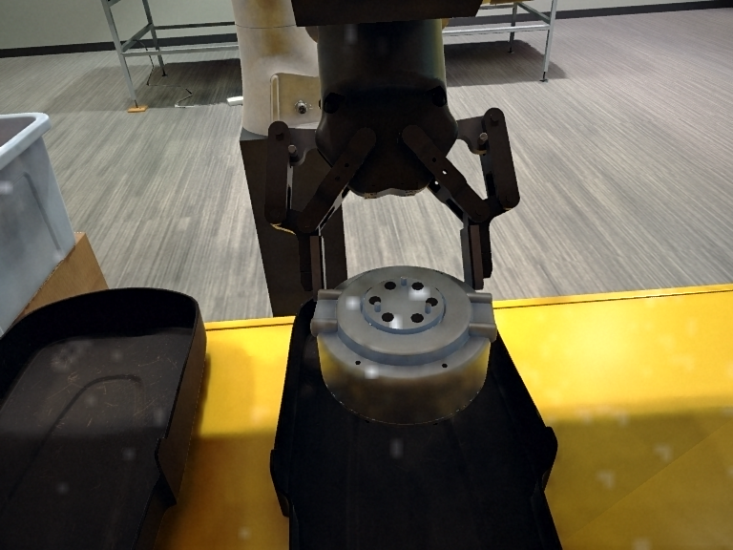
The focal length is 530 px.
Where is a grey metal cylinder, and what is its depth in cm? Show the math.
Location: (395, 337)
Edges: (318, 346), (490, 346)
Size in the image = 490 − 318 = 172 px
True size ≈ 8.7 cm
Depth = focal length × true size / size in the image = 530 × 8.7 / 172 = 26.8 cm
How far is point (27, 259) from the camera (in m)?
1.15
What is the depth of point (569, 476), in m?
0.31
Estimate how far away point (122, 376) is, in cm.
38.8
